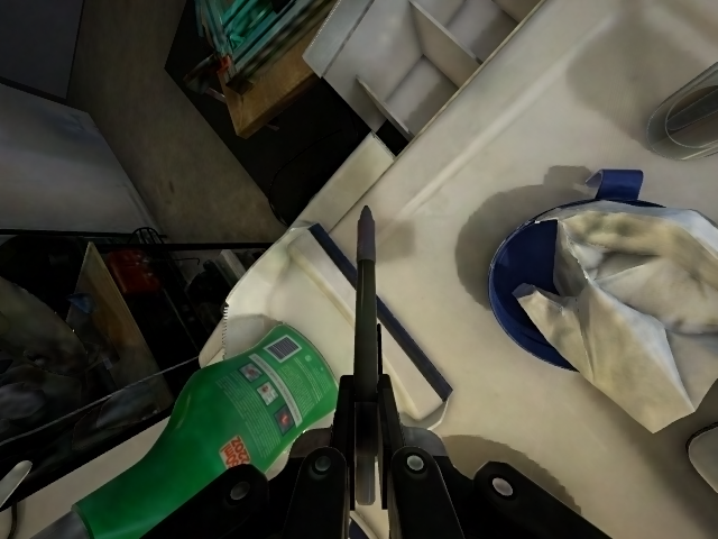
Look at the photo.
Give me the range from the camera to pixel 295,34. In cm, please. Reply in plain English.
Close to 44.2 cm.
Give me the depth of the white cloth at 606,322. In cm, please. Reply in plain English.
Maybe 12.1 cm.
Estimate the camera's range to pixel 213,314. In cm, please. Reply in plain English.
Approximately 106.1 cm.
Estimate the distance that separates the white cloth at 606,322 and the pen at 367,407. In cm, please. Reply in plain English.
Estimated: 12.9 cm.
